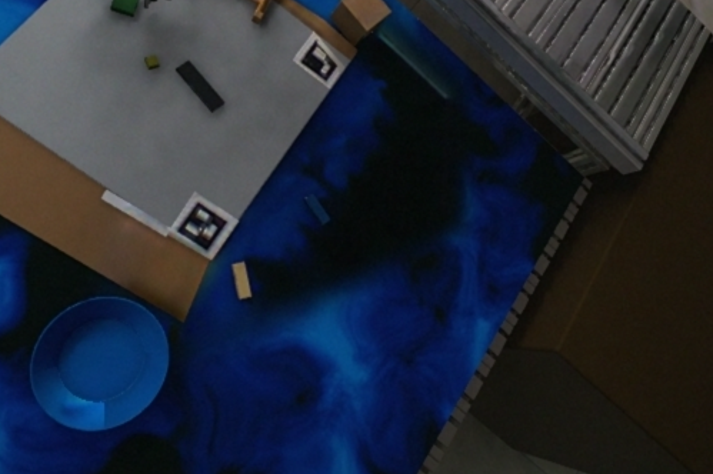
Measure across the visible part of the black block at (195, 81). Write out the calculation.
Real size ~ 8.0 cm
Edges: (181, 64), (218, 107)
Size in pixels = sqrt((218 - 181)**2 + (107 - 64)**2) = 57 px
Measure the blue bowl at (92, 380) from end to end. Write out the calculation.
Real size ~ 14.9 cm
Edges: (54, 318), (144, 408)
Size in pixels = sqrt((144 - 54)**2 + (408 - 318)**2) = 127 px
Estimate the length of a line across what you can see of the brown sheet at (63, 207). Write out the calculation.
Real size ~ 9.7 cm
Edges: (44, 241), (84, 173)
Size in pixels = sqrt((84 - 44)**2 + (241 - 173)**2) = 79 px
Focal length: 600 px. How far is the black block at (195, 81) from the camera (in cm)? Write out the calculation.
Depth = focal length * real size / size in pixels = 600 * 8.0 / 57 = 84.2 cm
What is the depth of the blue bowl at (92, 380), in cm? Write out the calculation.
Depth = focal length * real size / size in pixels = 600 * 14.9 / 127 = 70.4 cm
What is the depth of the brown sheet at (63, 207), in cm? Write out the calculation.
Depth = focal length * real size / size in pixels = 600 * 9.7 / 79 = 73.7 cm
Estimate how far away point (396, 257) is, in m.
0.930
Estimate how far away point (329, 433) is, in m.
0.831
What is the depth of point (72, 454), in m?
0.715
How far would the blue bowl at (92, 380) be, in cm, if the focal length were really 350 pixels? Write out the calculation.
Depth = focal length * real size / size in pixels = 350 * 14.9 / 127 = 41.1 cm
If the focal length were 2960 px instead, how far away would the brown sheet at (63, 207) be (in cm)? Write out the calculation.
Depth = focal length * real size / size in pixels = 2960 * 9.7 / 79 = 363.4 cm
